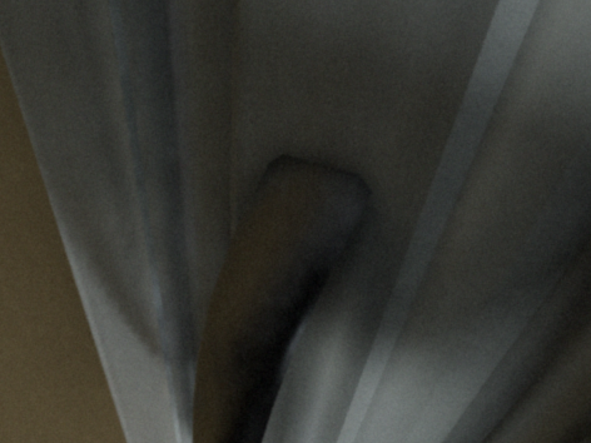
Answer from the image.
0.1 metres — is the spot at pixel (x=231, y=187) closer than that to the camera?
yes
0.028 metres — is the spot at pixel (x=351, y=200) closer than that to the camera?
no
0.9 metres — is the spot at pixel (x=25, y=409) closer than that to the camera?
yes
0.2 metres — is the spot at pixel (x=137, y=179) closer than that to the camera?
yes
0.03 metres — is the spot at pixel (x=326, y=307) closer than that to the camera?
no
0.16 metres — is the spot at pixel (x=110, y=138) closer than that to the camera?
yes
